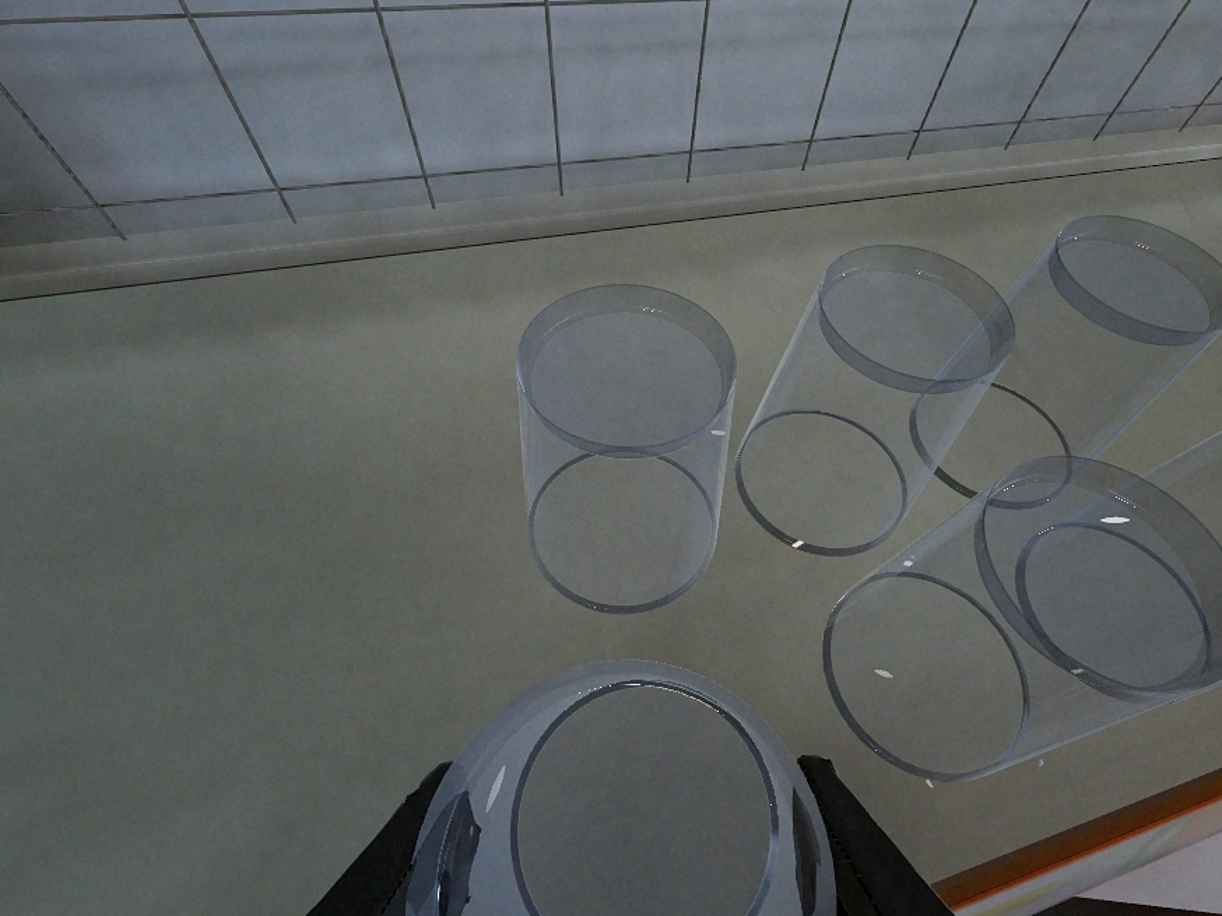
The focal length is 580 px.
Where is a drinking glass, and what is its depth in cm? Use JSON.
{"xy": [592, 355], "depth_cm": 14.5}
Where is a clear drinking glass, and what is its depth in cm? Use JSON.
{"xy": [1032, 646], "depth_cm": 11.0}
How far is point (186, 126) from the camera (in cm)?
25.7
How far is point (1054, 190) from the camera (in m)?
0.347
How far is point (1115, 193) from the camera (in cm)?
35.0
